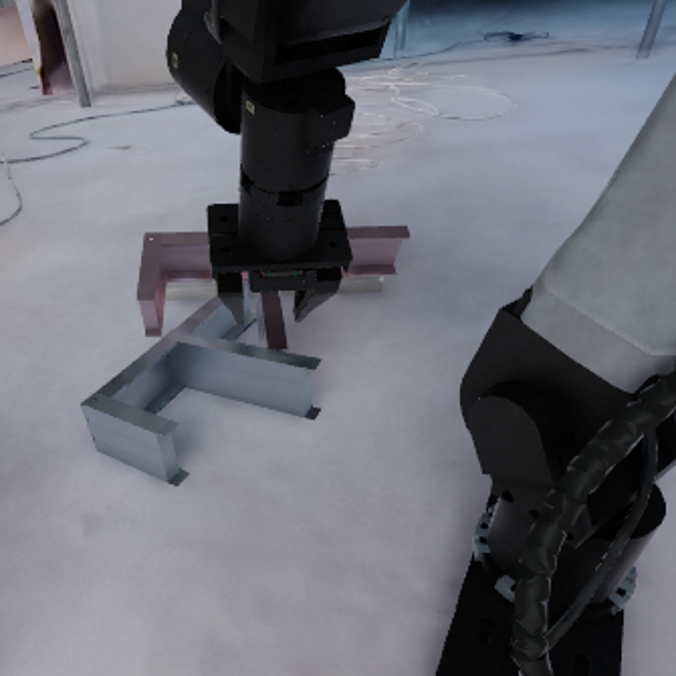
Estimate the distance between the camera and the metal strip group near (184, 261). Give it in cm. That's 51.0cm.
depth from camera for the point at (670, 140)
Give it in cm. Maybe 17.9cm.
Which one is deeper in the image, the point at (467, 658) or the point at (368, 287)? Probably the point at (368, 287).
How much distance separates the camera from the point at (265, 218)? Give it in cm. It's 35.0cm away.
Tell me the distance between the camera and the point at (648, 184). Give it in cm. About 18.6cm from the camera.
